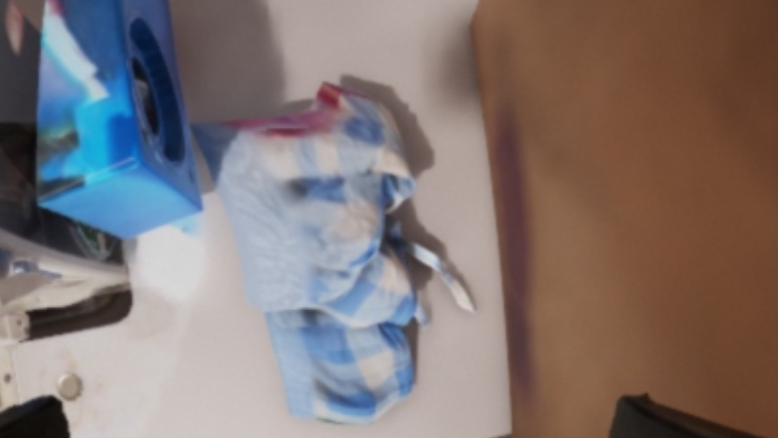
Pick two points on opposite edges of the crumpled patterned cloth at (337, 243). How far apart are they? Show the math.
True size ≈ 21.9 cm
Opposite edges: (288, 115), (399, 402)
Apparent size = √((399 − 288)² + (402 − 115)²) = 308 px
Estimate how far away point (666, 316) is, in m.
0.19
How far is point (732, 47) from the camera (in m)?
0.13
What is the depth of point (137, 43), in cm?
34.1
